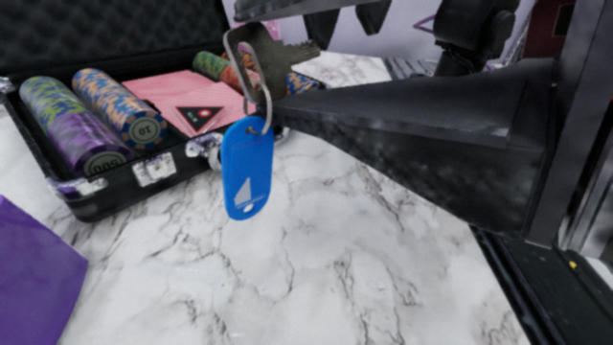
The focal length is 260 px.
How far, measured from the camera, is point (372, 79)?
504 millimetres

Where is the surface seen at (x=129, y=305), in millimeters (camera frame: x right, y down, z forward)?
(-104, 78, 153)

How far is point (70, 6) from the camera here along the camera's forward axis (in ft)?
0.98

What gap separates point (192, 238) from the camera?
0.19 meters

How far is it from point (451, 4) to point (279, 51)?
0.36 m

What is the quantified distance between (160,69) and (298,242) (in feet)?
1.06

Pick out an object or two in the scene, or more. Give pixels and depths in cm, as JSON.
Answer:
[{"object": "silver key", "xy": [250, 35], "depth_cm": 8.3}, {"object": "blue key tag", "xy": [243, 152], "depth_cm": 9.4}]

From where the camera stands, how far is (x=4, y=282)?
0.373ft

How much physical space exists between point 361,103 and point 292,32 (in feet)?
2.13

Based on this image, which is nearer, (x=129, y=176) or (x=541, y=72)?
(x=541, y=72)

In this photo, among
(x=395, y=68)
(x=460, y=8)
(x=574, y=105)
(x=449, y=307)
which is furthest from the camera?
(x=395, y=68)

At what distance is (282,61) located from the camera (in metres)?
0.10

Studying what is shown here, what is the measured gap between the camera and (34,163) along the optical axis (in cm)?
23.8

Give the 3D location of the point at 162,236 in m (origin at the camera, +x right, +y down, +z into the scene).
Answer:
(-0.106, 0.047, 0.191)

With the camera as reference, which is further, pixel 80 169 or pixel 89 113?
pixel 89 113

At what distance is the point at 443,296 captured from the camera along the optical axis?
17.4cm

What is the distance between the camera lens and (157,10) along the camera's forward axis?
0.36 metres

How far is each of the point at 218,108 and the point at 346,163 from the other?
15.1 cm
